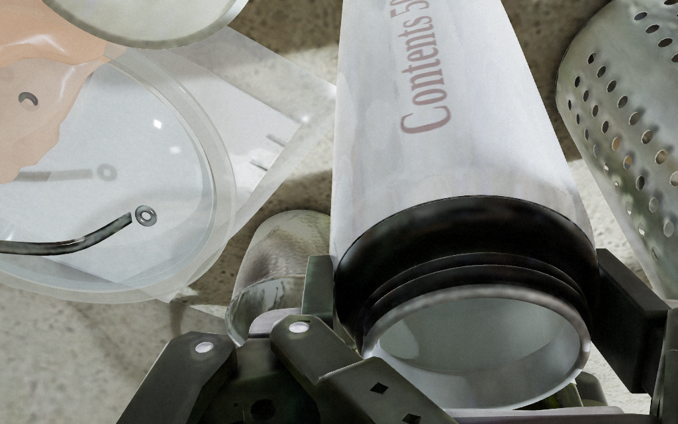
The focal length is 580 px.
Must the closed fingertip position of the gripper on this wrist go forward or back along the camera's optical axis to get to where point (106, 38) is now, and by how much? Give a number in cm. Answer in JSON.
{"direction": "forward", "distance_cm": 5.4}

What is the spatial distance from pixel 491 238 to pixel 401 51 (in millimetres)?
77

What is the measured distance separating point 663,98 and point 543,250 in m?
0.180

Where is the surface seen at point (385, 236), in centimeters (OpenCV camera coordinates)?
(1.1, 0.6, 13.5)

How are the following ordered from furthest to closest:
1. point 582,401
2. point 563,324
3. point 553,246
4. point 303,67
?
point 582,401 > point 303,67 > point 563,324 > point 553,246

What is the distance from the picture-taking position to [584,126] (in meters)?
0.323

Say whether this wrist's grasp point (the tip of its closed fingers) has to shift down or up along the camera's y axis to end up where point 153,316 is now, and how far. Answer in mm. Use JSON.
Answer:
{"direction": "down", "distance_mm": 69}

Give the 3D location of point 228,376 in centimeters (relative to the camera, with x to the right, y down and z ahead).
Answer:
(-2.1, 3.1, 11.1)

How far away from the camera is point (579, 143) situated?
1.106 ft

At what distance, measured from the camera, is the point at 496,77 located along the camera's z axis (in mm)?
168

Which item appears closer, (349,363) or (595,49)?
(349,363)

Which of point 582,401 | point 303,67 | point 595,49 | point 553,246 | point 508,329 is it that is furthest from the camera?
point 582,401

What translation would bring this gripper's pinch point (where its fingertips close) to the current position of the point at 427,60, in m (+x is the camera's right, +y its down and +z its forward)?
(-0.007, -0.062, 0.002)

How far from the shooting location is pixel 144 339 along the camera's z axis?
465 millimetres

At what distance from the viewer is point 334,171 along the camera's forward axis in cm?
17.8

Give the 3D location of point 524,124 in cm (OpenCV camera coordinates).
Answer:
(4.9, -2.3, 15.4)

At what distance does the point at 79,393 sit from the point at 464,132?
37.0cm

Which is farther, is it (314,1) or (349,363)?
(314,1)

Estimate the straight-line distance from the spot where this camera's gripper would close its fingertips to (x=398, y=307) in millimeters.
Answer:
47

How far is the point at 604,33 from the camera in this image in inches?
12.63

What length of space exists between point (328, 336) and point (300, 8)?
0.258 m

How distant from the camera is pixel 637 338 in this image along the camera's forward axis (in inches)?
5.13

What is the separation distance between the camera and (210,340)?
0.376ft

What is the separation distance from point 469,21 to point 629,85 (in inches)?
5.57

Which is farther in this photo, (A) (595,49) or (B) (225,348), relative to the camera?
(A) (595,49)

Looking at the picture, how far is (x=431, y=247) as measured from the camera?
0.435 ft
